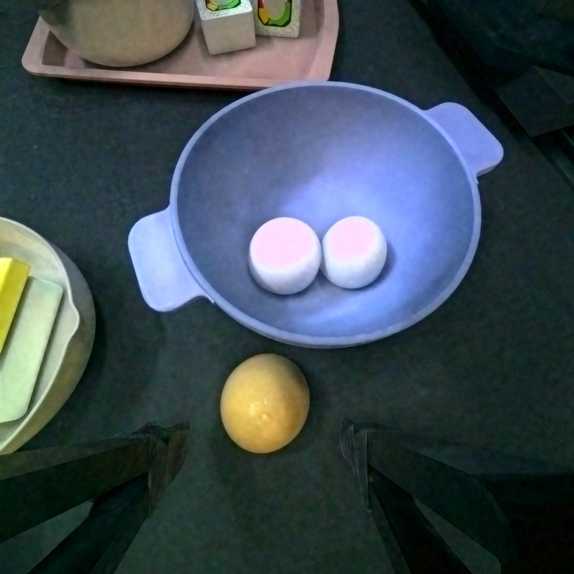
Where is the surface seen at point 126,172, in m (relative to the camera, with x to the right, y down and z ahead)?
(-0.106, -0.075, 0.166)

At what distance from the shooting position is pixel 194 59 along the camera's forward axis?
0.193m

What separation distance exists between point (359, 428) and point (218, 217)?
0.114m

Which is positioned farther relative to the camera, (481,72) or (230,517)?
(481,72)

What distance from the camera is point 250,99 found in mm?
112

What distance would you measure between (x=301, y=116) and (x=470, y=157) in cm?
8.0

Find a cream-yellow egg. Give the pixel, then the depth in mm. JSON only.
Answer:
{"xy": [255, 417], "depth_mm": 94}

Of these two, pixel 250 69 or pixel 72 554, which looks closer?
pixel 72 554

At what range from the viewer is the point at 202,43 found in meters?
0.199

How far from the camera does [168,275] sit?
9.0cm

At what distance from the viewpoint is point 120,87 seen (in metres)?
0.188

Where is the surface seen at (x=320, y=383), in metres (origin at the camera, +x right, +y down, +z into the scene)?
(0.017, 0.050, 0.130)

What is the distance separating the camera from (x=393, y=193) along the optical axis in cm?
13.9

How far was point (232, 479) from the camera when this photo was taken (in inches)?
4.62

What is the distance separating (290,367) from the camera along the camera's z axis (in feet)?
0.384

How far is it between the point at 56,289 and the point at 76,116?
0.135 m

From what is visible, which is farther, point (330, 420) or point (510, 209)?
point (510, 209)

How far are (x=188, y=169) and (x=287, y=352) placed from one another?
0.320 ft
